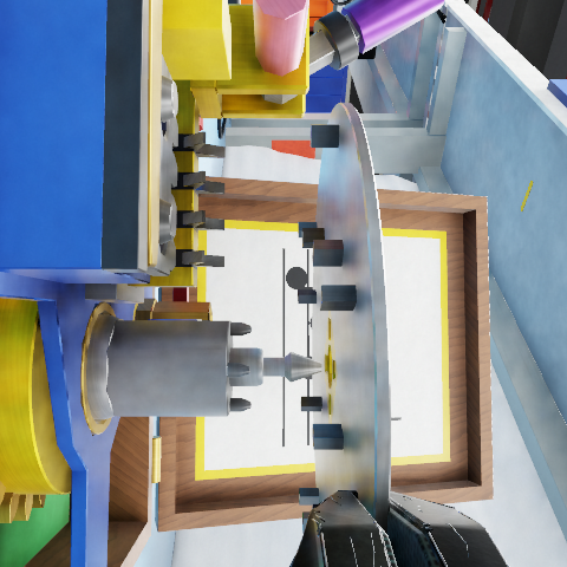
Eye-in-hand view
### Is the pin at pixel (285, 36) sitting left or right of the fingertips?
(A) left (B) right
(A) left

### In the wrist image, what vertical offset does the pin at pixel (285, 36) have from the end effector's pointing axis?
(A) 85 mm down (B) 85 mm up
(B) 85 mm up

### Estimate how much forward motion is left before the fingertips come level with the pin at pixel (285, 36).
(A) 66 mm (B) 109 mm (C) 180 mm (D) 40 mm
(D) 40 mm

